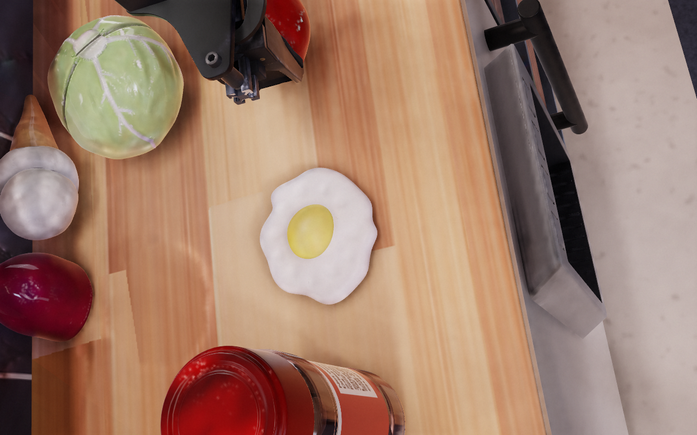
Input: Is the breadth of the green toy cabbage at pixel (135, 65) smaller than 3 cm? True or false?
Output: False.
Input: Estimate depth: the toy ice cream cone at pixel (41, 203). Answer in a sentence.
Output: The depth of the toy ice cream cone at pixel (41, 203) is 37.2 cm.
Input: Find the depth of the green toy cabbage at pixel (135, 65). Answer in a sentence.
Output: From the lens, the green toy cabbage at pixel (135, 65) is about 34.8 cm away.
